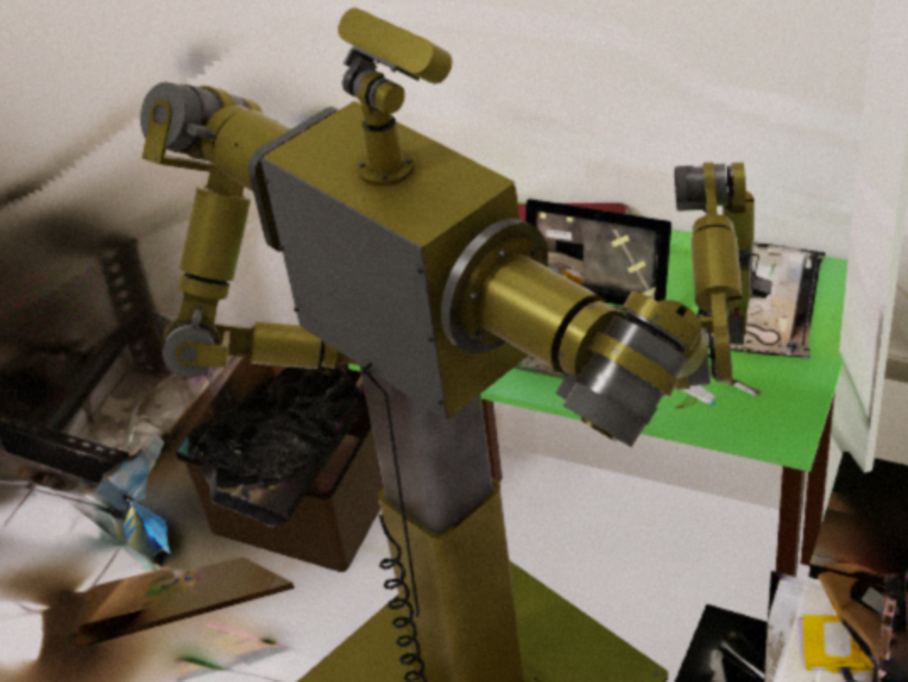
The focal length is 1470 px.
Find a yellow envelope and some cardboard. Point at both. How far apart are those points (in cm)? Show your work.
Yellow envelope: pixel (820, 643), depth ≈ 235.9 cm
Cardboard: pixel (190, 593), depth ≈ 312.0 cm
Difference across the image ≈ 119.2 cm
Depth difference = 312.0 - 235.9 = 76.1 cm
Distance = √(difference across the image² + depth difference²) = √(119.2² + 76.1²) = 141.4 cm
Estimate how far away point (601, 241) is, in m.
2.574
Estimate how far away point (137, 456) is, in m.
3.301
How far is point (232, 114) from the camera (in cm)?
205.2
